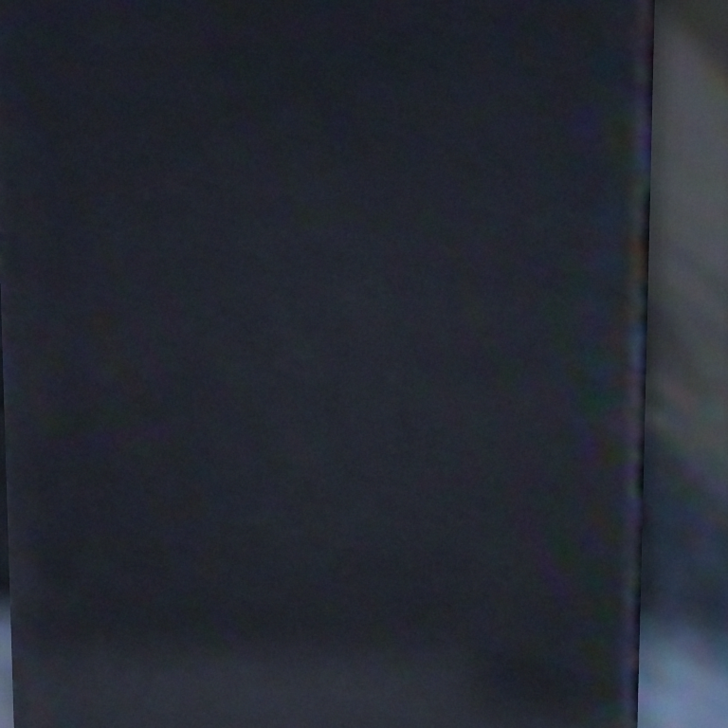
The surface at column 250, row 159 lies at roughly 6.9 centimetres from the camera.
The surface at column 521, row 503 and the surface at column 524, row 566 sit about 0.7 centimetres from each other.
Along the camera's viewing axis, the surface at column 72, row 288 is 7.1 centimetres out.
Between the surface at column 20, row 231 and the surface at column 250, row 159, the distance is 2.4 centimetres.
